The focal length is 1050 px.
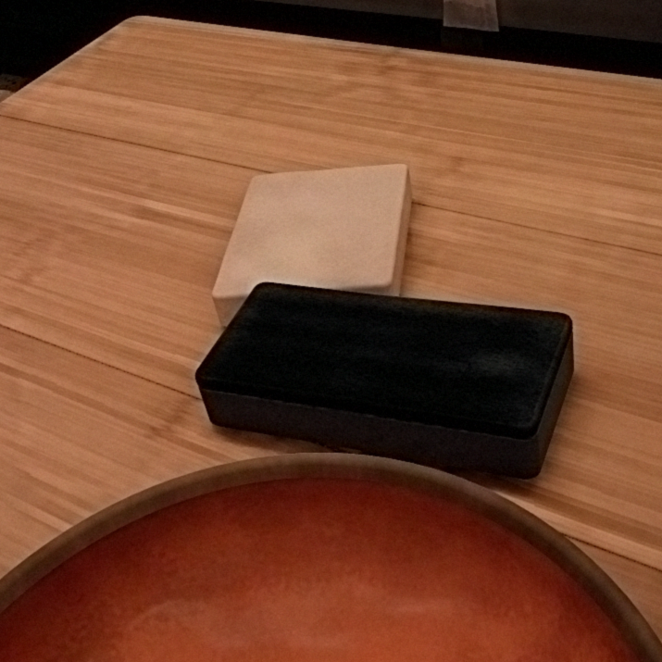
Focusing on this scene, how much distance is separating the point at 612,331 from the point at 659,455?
67 mm

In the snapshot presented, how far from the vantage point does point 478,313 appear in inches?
15.40

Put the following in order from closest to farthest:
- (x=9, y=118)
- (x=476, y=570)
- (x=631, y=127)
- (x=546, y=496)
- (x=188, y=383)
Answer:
1. (x=476, y=570)
2. (x=546, y=496)
3. (x=188, y=383)
4. (x=631, y=127)
5. (x=9, y=118)

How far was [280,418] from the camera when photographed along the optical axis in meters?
0.389

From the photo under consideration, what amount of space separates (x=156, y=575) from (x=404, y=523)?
7.7 cm

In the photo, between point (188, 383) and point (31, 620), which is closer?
point (31, 620)

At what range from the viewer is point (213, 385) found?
39.0cm

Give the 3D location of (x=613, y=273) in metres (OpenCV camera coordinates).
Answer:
(0.118, -0.024, 0.438)

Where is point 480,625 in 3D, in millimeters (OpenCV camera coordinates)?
(42, 83, 296)

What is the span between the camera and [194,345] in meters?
0.449

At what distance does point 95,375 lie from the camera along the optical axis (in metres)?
0.445

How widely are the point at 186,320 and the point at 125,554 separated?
167mm

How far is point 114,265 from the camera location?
1.665ft

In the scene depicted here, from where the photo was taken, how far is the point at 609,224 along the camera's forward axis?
1.521ft

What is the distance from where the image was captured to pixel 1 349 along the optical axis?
47.1 cm

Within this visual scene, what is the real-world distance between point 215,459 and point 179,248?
0.147 m

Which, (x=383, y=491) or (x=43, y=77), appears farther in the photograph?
(x=43, y=77)
